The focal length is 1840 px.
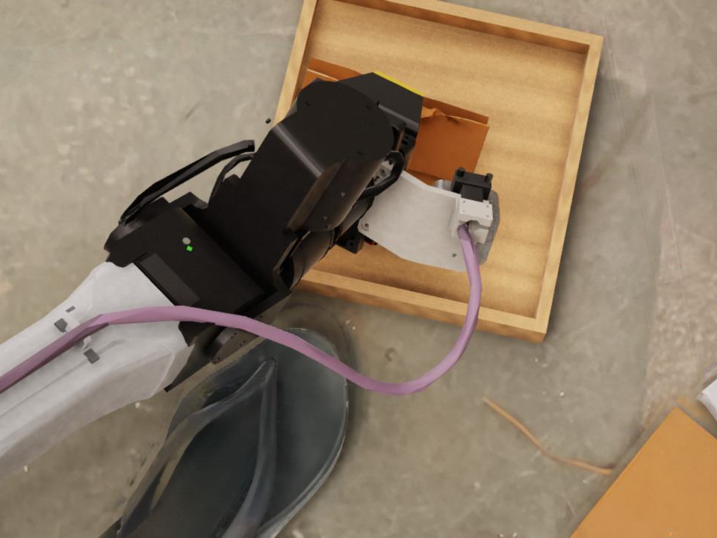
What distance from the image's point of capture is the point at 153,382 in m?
0.93

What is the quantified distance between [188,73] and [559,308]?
11.51 inches

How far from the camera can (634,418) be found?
117.8 cm

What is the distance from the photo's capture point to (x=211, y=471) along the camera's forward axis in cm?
112.8

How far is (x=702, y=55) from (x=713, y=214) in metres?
0.11

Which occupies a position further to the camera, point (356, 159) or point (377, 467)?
point (377, 467)

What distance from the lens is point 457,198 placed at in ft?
3.48

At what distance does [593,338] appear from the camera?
119.2cm

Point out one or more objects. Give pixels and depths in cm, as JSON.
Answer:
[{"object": "wooden tray", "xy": [404, 305], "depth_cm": 117.4}]

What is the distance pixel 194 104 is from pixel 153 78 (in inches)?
1.33

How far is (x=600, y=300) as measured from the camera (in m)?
1.20

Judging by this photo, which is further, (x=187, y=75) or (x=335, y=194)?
(x=187, y=75)

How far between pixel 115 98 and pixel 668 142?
37.1 centimetres

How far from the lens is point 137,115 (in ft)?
4.01

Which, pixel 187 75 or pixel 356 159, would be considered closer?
pixel 356 159

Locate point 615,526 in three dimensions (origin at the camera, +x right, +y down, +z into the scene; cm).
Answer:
(16.0, 16.1, 115.1)

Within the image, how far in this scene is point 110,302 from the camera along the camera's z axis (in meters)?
0.91

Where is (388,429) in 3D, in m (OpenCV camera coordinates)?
(0.019, 0.102, 1.168)
